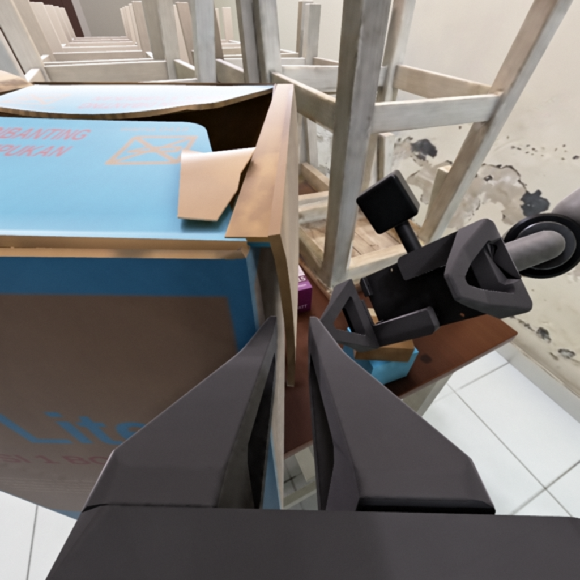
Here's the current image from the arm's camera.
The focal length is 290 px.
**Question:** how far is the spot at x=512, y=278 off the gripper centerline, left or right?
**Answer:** My estimate is 5.7 inches right.

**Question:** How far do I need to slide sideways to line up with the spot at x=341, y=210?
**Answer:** 3.2 inches right to line up with the spot at x=341, y=210.

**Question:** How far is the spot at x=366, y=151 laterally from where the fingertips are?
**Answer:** 4.2 inches right, roughly.

